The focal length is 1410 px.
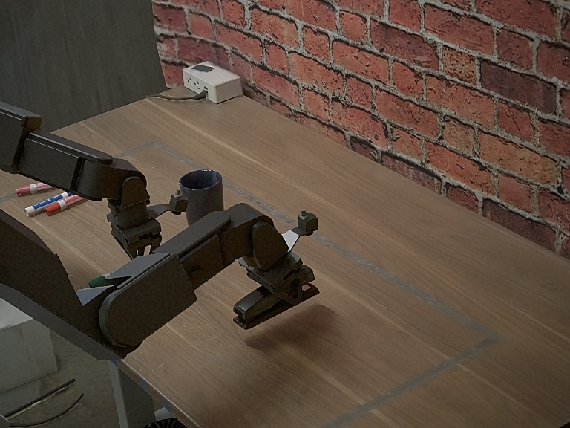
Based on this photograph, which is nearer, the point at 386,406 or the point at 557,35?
the point at 386,406

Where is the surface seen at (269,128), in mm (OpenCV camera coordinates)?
(-34, -184, 3024)

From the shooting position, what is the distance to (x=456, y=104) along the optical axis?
8.407 ft

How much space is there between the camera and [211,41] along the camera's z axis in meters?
3.256

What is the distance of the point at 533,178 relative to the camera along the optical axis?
2.461 meters

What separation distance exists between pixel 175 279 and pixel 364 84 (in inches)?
34.11

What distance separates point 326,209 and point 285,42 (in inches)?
18.15

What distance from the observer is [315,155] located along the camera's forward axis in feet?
9.479

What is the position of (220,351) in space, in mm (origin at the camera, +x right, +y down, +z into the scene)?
(-105, 225, 2301)

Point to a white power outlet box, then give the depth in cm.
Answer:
(205, 77), 317.6 cm

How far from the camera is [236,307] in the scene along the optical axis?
2.295 meters

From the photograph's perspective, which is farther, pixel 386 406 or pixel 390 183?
pixel 390 183

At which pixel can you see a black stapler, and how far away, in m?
(269,307), 2.309 m

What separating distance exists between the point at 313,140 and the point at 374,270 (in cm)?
54.6

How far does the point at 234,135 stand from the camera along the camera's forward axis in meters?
3.008

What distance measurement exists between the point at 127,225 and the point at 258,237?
1.154 ft

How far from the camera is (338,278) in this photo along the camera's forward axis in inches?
97.07

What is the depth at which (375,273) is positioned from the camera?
2.467 meters
